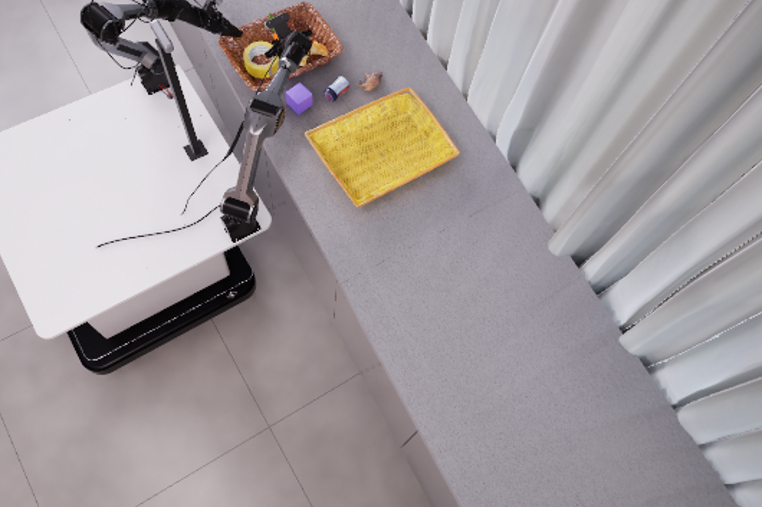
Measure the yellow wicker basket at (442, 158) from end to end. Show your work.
Real span: about 38.4 cm
Edges: (329, 171), (435, 116)
Span in pixels = sqrt((435 - 329)^2 + (171 - 116)^2) = 119 px
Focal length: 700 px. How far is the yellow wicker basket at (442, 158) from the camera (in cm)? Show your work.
Depth = focal length * real span / span in pixels = 700 * 38.4 / 119 = 225.9 cm
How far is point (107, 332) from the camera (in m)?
2.47
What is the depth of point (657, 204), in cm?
163.7
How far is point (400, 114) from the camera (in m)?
2.25
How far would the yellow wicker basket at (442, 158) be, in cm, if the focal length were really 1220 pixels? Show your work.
Depth = focal length * real span / span in pixels = 1220 * 38.4 / 119 = 393.7 cm
